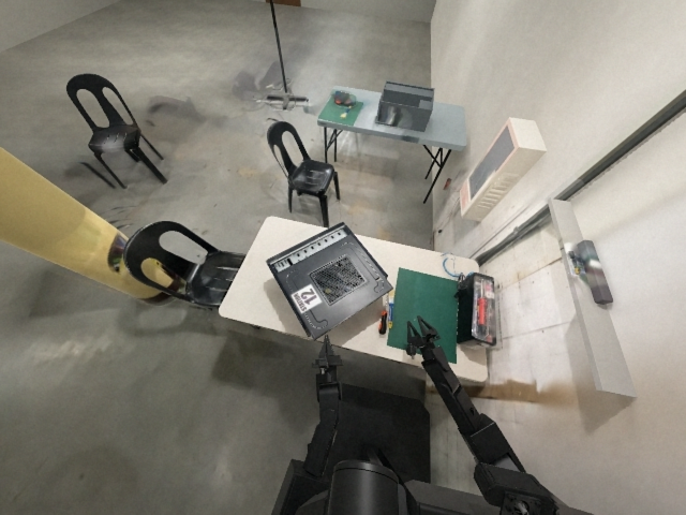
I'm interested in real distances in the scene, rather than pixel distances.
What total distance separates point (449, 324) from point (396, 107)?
5.201 ft

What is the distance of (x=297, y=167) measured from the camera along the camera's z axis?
2.021 m

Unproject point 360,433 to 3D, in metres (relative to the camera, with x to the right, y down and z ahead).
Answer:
(0.098, 0.982, 1.231)

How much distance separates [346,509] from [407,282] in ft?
2.908

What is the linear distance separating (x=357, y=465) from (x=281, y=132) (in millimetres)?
1989

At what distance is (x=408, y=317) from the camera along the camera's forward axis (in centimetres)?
103.9

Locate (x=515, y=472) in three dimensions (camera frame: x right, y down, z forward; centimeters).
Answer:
(26.7, 33.3, 34.2)

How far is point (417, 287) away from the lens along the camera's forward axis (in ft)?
3.659

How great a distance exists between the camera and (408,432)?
1242mm

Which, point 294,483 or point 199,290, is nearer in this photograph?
point 294,483

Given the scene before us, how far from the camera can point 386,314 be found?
1.017m

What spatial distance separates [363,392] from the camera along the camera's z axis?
4.360ft

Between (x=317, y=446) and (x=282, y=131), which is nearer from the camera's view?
(x=317, y=446)

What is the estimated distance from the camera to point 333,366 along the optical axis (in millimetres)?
722

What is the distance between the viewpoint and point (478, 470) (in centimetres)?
34.0

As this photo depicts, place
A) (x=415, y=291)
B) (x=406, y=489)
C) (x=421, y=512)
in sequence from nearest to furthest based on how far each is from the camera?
(x=421, y=512) → (x=406, y=489) → (x=415, y=291)

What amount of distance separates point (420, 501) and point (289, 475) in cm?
40.9
